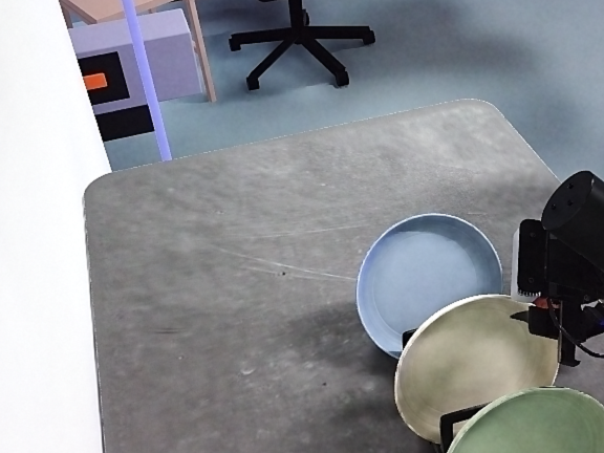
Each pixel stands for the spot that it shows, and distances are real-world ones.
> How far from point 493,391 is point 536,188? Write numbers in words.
Forty-eight centimetres.
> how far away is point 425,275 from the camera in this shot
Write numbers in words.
One hundred one centimetres.
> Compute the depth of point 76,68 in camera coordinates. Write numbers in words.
One hundred eighty-five centimetres.
